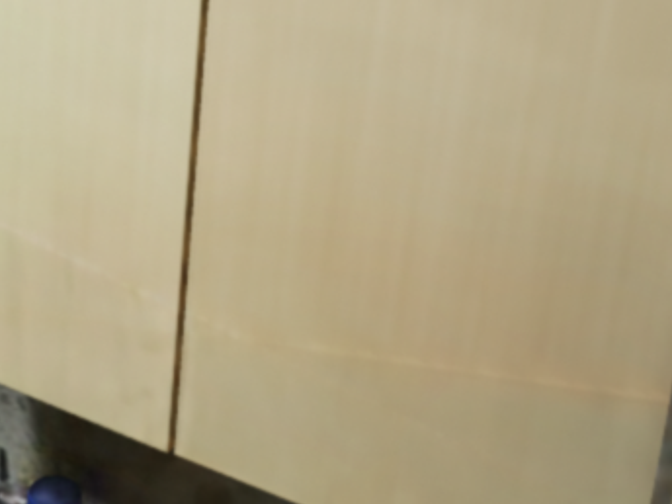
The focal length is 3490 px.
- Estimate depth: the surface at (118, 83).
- 2.00 metres
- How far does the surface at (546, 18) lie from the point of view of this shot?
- 1.84 metres
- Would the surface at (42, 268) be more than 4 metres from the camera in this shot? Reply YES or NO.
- NO
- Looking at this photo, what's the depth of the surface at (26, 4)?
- 2.01 metres
